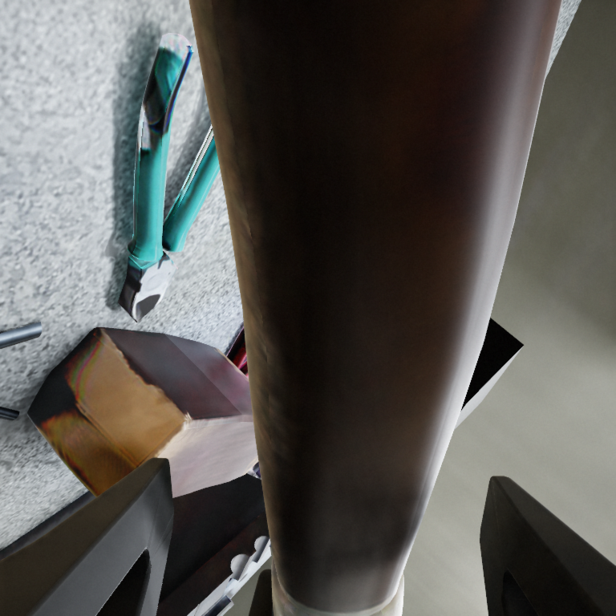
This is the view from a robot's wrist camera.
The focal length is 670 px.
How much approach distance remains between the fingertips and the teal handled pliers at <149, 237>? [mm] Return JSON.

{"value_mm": 207}

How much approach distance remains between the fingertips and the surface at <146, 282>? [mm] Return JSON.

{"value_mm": 222}

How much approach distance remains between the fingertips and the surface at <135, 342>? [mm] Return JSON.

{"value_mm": 239}

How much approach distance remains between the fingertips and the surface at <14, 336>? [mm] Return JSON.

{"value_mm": 180}

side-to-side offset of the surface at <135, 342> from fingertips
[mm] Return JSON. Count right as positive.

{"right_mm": -112}

